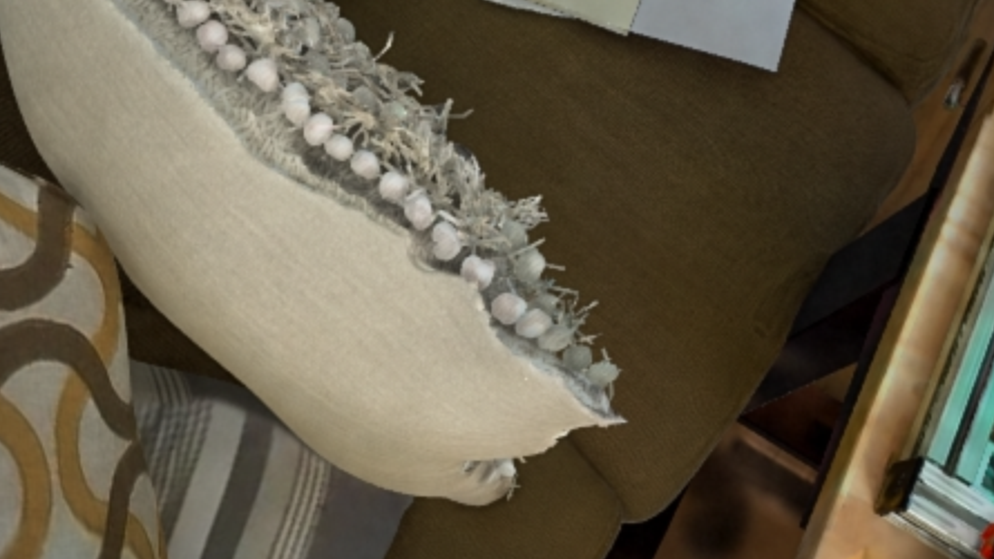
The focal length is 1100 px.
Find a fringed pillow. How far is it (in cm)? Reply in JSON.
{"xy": [349, 318], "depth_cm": 57.5}
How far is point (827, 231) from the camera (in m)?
1.107
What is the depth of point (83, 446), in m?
0.591
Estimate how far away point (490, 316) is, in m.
0.540
